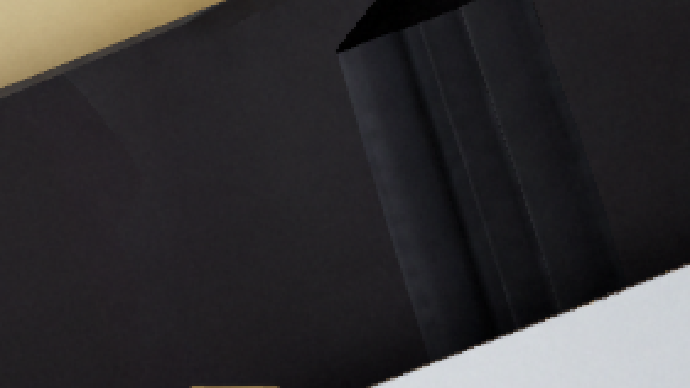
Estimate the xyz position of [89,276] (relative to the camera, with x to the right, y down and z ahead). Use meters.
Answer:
(-0.027, 0.009, 0.164)

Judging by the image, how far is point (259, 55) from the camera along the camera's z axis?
156mm

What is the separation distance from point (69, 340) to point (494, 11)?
0.187ft

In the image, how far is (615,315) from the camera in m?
0.132

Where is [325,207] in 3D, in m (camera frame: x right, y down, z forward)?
(-0.002, 0.001, 0.155)

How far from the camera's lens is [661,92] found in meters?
0.143

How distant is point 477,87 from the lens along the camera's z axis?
15.0cm

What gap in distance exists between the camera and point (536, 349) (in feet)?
0.440

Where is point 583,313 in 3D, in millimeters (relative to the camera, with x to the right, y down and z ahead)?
(20, 10, 133)

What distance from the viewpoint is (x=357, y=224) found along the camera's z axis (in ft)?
0.504

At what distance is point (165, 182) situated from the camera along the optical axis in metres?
0.160

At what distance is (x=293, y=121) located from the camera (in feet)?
0.510

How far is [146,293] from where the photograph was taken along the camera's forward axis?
0.162 meters
